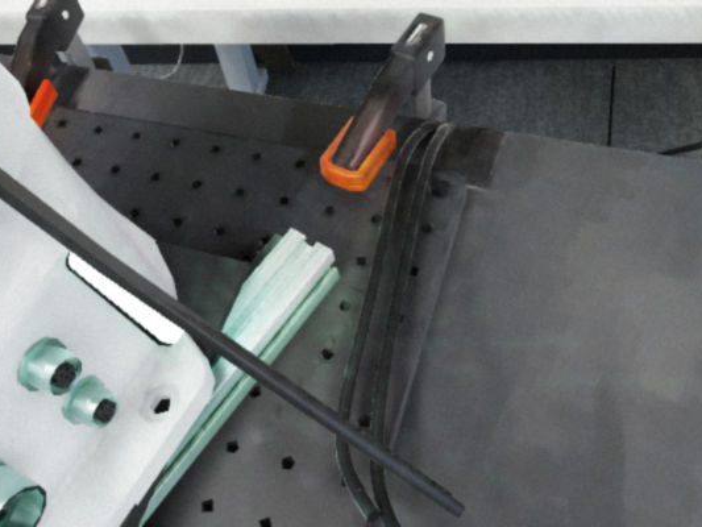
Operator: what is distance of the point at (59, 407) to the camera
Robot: The camera sees the point at (59, 407) at a depth of 24cm.
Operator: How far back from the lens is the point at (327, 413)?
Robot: The point at (327, 413) has a depth from the camera of 20cm.
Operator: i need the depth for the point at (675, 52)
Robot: Looking through the camera, the point at (675, 52) is about 142cm away.
